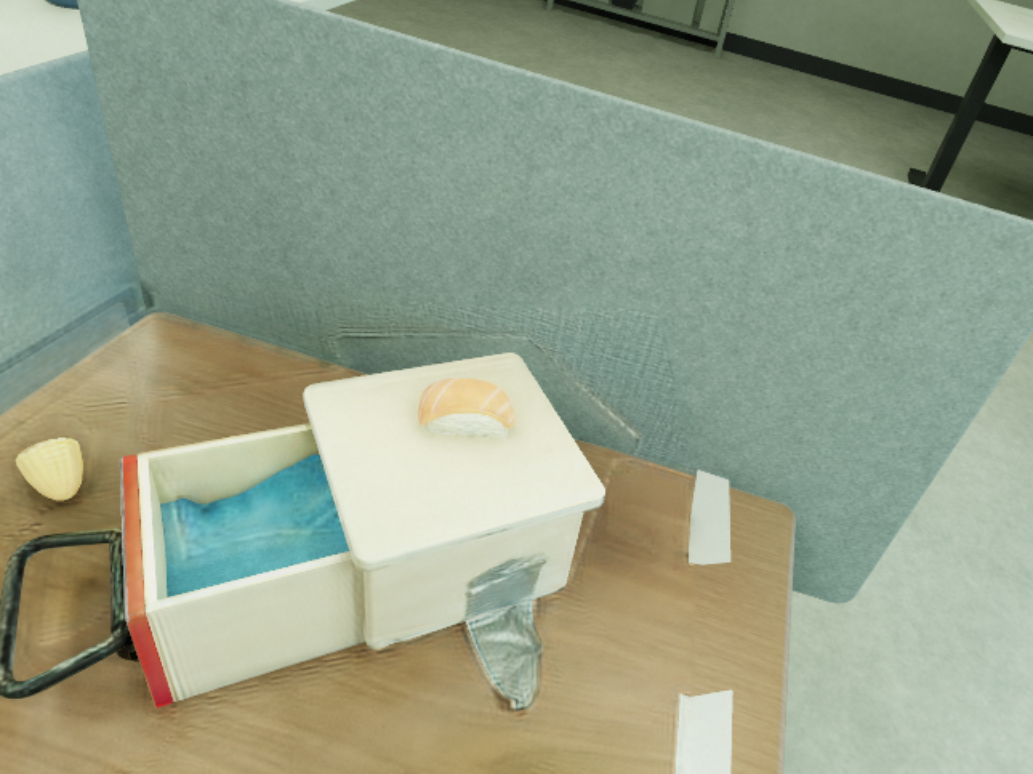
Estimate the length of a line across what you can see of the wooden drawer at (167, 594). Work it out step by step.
Actual size ≈ 13.8 cm
Edges: (124, 456), (199, 693)
Apparent size = sqrt((199 - 124)^2 + (693 - 456)^2) = 249 px
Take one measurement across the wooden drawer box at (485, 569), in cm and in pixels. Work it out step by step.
Actual size ≈ 22.5 cm
Edges: (433, 365), (522, 709)
Apparent size = sqrt((522 - 433)^2 + (709 - 365)^2) = 355 px
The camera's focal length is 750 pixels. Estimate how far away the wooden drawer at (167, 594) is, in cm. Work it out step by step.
Depth = focal length * actual size / apparent size = 750 * 13.8 / 249 = 41.6 cm
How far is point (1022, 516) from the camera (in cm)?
168.9
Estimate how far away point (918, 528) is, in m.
1.593
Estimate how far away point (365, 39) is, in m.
0.491
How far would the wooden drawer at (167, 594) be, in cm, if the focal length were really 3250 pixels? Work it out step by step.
Depth = focal length * actual size / apparent size = 3250 * 13.8 / 249 = 180.1 cm
